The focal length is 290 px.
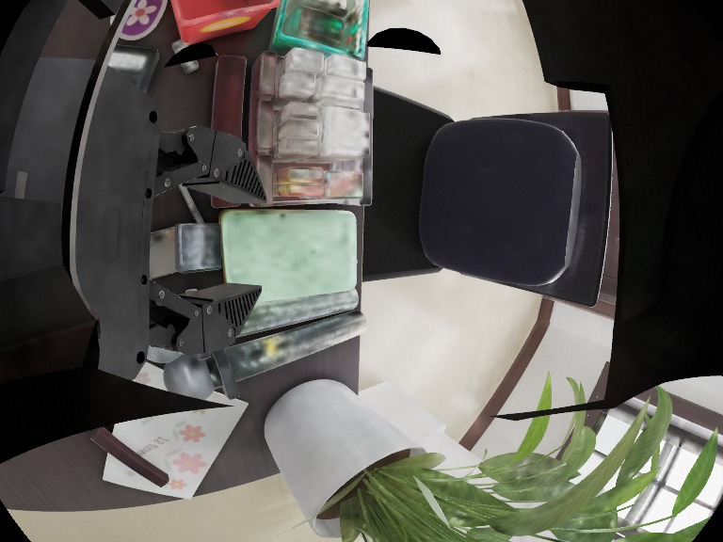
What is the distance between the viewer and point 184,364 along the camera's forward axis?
0.739 ft

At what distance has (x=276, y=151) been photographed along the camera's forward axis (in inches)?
9.28

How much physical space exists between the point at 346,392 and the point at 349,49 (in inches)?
15.74

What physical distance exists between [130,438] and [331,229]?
34.3 centimetres

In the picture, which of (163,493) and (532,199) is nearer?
(163,493)

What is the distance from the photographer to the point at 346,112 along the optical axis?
22.1 centimetres

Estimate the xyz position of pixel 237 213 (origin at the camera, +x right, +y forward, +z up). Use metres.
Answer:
(-0.106, 0.235, 0.050)

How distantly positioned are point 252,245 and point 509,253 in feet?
1.634

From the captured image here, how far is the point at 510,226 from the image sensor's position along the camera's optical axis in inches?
21.00

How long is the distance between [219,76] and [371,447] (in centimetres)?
37.1

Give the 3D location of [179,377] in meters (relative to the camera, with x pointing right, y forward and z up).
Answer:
(-0.164, 0.218, -0.096)

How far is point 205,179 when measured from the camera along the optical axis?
124mm

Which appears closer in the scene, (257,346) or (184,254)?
(184,254)

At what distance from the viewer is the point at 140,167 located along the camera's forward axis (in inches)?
2.39

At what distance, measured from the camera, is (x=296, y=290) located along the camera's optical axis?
28.3cm

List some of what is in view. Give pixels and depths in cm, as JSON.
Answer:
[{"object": "dark rounded square slab", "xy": [475, 223], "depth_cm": 57.9}, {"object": "long dark red block", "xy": [232, 116], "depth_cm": 22.1}, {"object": "gray ball-ended rod", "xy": [313, 337], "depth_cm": 31.1}, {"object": "small dark gray box", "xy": [190, 253], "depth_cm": 22.6}, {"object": "potted plant", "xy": [346, 438], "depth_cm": 25.9}, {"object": "pale green rectangular block", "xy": [270, 260], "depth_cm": 26.2}]

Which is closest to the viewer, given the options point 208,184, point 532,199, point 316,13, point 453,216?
point 208,184

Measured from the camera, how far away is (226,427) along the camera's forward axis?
0.994 ft
